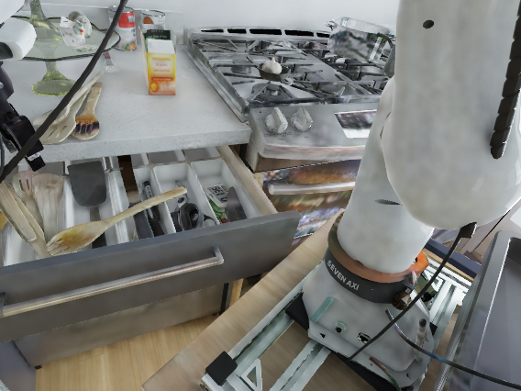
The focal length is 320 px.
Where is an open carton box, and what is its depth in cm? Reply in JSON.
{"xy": [156, 68], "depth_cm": 79.3}
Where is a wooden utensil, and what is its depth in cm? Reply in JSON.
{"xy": [76, 233], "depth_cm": 59.8}
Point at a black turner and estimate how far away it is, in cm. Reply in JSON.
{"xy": [93, 181], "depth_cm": 72.6}
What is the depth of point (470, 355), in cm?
36.1
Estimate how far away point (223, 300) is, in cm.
129.3
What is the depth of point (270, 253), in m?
0.67
